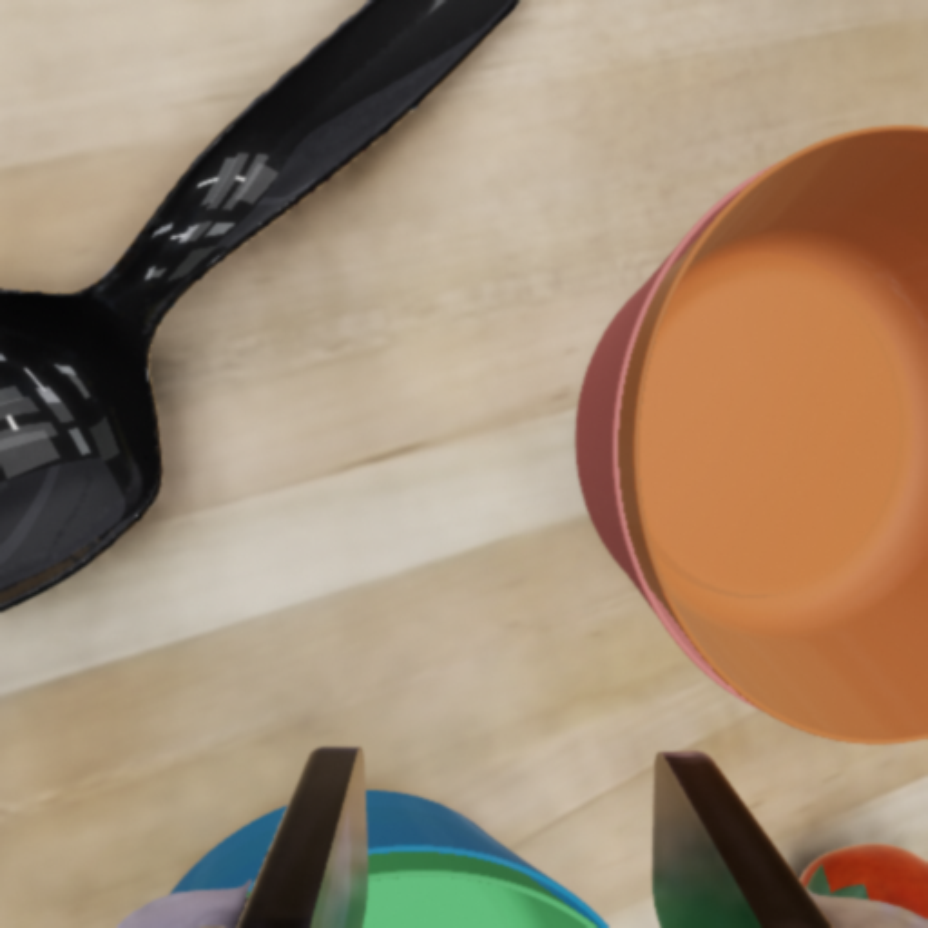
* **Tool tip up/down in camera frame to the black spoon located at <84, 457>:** up
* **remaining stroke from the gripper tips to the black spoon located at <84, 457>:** 6.2 centimeters
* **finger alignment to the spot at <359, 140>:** 2.8 centimeters to the left, then 10.8 centimeters up
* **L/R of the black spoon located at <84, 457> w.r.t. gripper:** left
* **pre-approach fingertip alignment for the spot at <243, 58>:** 5.4 centimeters to the left, then 12.8 centimeters up
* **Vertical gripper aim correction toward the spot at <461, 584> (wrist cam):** up
